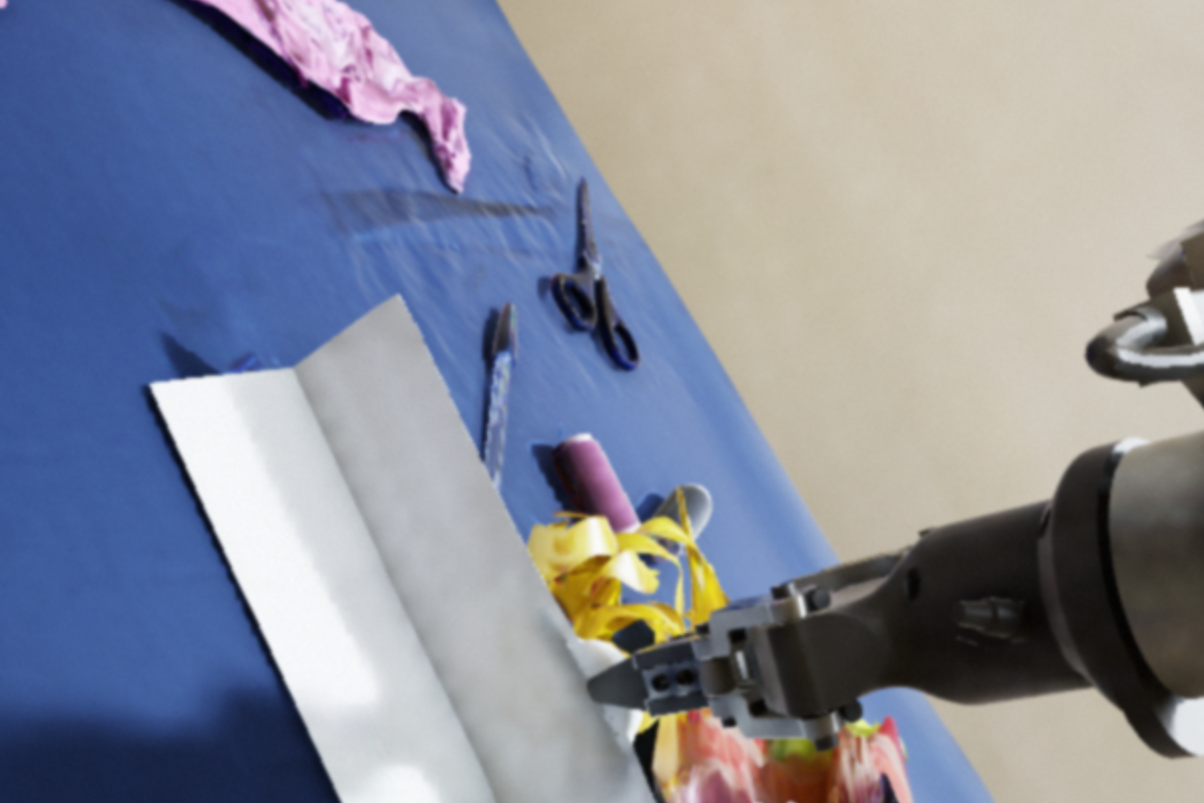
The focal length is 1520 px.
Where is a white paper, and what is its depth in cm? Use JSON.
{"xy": [326, 486], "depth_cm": 51.9}
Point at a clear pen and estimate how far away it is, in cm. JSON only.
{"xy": [502, 370], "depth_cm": 67.6}
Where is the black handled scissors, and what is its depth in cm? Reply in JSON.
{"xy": [603, 310], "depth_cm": 79.2}
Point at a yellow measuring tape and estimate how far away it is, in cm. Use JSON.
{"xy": [576, 572], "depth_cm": 61.7}
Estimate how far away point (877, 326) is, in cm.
118.6
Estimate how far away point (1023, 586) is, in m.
0.370
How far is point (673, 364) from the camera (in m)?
0.845
